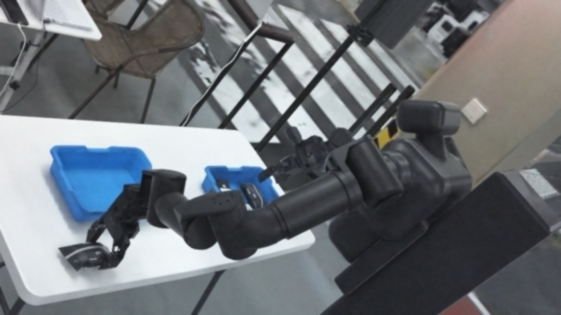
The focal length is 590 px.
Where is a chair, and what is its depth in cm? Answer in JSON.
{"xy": [142, 58], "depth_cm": 320.1}
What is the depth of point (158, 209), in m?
1.28
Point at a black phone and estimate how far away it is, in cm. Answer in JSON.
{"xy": [10, 8], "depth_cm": 217.2}
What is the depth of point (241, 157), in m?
2.37
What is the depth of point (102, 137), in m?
1.90
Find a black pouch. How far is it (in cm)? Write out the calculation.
Location: (97, 255)
Edge pixels: (82, 242), (87, 267)
Size in the image = √((87 - 82)² + (267 - 242)²) = 25 px
Real size ≈ 6.7 cm
Distance from the camera = focal length × real size / size in the image = 590 × 6.7 / 25 = 158.1 cm
